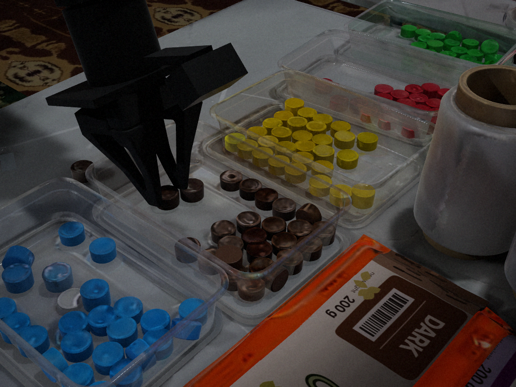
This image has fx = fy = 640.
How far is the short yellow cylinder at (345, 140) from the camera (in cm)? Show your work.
True size ≈ 1.8 cm
Opposite edges: (334, 140), (354, 140)
Apparent size = 354 - 334 = 20 px
Distance from the camera = focal length · true size / apparent size = 640 · 1.8 / 20 = 57.6 cm
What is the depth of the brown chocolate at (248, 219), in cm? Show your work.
True size ≈ 1.9 cm
Opposite edges: (236, 224), (260, 216)
Apparent size = √((260 - 236)² + (224 - 216)²) = 25 px
Distance from the camera = focal length · true size / apparent size = 640 · 1.9 / 25 = 48.6 cm
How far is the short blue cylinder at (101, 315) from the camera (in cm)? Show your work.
True size ≈ 2.0 cm
Opposite edges: (92, 333), (108, 305)
Apparent size = √((108 - 92)² + (333 - 305)²) = 32 px
Distance from the camera = focal length · true size / apparent size = 640 · 2.0 / 32 = 40.0 cm
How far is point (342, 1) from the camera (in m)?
1.775
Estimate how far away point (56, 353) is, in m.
0.372
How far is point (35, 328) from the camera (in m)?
0.396
